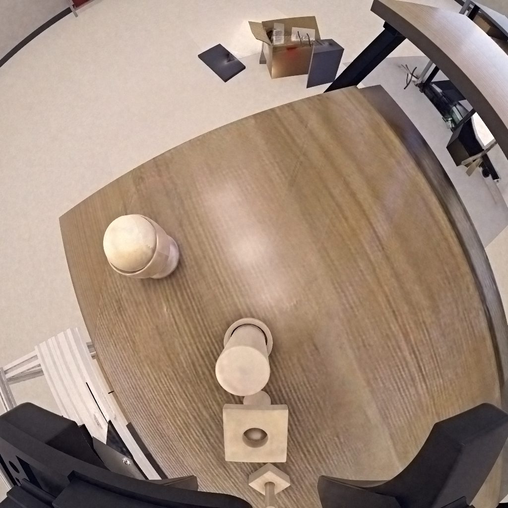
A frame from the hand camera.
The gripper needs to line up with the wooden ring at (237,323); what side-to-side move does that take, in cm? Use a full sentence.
The TCP must translate sideways to align with the wooden ring at (237,323), by 1.7 cm left.

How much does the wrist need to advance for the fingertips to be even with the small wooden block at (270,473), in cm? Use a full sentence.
Along the gripper's pointing direction, the small wooden block at (270,473) lies ahead of the fingertips by 7.3 cm.

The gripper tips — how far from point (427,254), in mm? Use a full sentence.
Point (427,254) sits 250 mm from the gripper's fingertips.

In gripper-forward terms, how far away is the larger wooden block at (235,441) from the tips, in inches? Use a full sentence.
The approach depth from the fingertips to the larger wooden block at (235,441) is about 1.4 in.

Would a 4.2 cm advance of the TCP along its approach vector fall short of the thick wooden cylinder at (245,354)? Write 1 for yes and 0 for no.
0

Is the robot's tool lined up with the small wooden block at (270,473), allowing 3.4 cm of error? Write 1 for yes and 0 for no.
0

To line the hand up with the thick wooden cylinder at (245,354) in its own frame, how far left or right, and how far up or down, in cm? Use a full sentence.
In the gripper's own frame, pointing the fingers straight at the thick wooden cylinder at (245,354) calls for a shift of 0.7 cm left and 8.1 cm up.

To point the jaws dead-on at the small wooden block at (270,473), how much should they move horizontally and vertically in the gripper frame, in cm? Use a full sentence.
The alignment correction needed for the small wooden block at (270,473) in the gripper's own frame is 1.2 cm right and 7.0 cm down.

